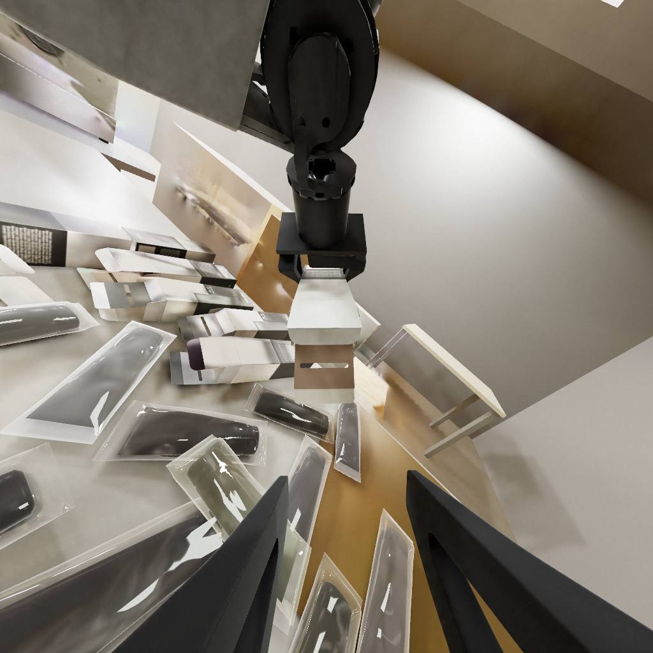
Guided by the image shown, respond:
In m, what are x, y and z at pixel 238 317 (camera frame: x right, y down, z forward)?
(-0.176, -0.019, 0.389)

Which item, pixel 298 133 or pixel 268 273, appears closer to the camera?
pixel 298 133

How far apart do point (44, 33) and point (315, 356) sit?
8.32 inches

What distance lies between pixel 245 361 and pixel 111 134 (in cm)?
123.8

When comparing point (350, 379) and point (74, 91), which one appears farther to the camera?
point (74, 91)

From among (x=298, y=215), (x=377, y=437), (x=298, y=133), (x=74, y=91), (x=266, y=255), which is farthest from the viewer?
(x=266, y=255)

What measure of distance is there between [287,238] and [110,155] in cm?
110.4

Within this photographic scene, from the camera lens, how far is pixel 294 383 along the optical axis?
195mm

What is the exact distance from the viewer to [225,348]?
31.4 cm

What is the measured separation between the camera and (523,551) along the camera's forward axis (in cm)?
3.4

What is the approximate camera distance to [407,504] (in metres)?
0.067

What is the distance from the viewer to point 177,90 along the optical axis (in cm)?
9.3

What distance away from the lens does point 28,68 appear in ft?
2.036

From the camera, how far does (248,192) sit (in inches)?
56.00

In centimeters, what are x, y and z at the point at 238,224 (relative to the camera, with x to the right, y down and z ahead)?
(-68.6, -79.5, 150.9)

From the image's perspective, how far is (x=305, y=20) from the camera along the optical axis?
0.092 meters

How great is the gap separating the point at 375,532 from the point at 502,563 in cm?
36.7
